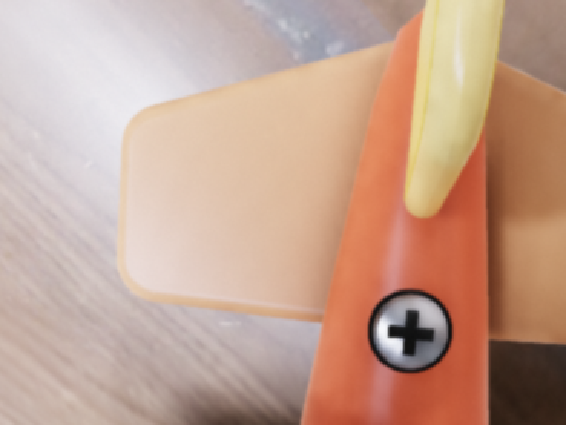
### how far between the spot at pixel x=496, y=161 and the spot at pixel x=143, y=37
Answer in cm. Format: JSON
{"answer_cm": 15.3}

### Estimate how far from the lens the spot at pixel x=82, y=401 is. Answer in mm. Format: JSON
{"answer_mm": 249}

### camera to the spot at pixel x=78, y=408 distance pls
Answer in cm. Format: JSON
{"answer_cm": 25.0}

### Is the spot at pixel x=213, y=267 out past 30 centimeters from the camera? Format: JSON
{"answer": false}

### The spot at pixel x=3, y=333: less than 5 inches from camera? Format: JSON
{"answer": false}

